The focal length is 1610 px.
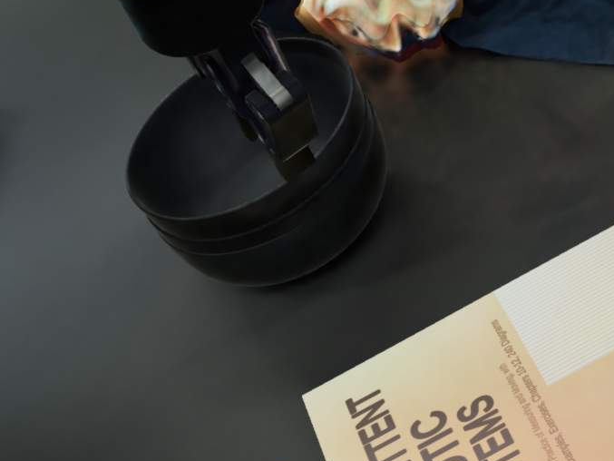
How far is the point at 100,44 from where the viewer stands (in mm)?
1453

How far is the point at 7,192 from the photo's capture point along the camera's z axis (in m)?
1.35

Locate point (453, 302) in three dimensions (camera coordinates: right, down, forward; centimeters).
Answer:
(9.2, 4.5, 101.8)

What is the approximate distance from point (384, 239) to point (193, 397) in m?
0.17

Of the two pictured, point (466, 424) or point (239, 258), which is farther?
point (239, 258)

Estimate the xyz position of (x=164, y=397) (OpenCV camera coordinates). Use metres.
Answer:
(-0.095, 0.111, 1.078)

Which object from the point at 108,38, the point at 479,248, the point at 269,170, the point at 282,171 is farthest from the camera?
the point at 108,38

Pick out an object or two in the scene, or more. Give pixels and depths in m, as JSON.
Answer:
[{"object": "black bowls", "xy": [339, 215], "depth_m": 1.043}, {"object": "black bowl", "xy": [351, 164], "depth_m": 1.036}]

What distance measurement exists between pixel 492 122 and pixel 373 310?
173mm

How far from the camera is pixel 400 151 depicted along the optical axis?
1.15m

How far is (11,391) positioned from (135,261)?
5.22 inches

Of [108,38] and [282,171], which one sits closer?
[282,171]

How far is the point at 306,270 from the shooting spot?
3.500 ft

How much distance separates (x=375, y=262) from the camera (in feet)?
3.53

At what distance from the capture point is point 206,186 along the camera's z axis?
3.744 feet

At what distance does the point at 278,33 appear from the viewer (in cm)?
133.0

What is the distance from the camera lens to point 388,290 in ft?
3.45

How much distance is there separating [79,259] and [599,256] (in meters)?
0.46
